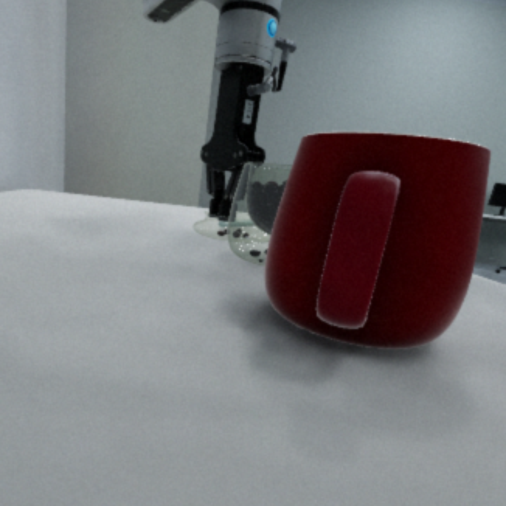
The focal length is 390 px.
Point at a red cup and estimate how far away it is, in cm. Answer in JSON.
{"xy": [368, 201], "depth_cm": 11.9}
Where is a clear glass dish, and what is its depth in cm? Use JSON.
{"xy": [219, 232], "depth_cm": 39.5}
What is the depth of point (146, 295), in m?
0.205
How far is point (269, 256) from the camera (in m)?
0.189
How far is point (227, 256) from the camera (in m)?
0.333
